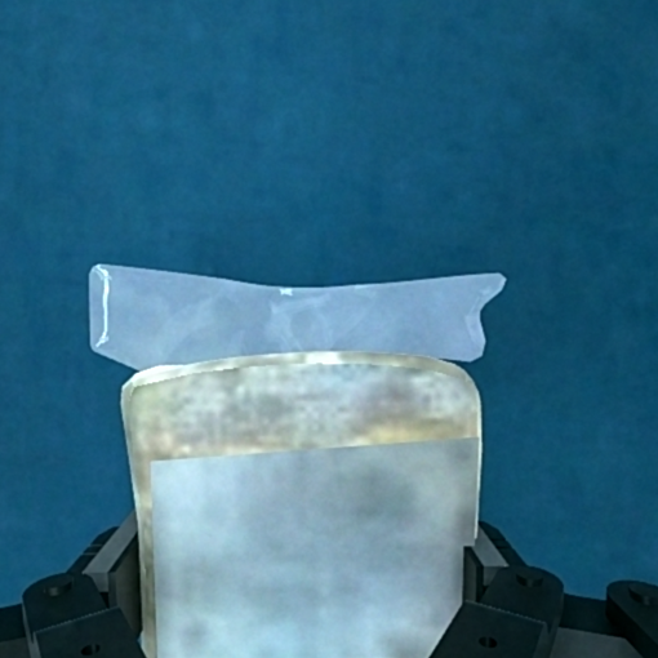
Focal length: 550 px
Along the camera's viewing axis, the surface at (399,548) is 12 centimetres out.
The surface at (253,44) sits 21 centimetres from the camera.
The surface at (613,168) sits 21 centimetres from the camera.
Looking through the camera, the surface at (269,459) is about 11 centimetres away.
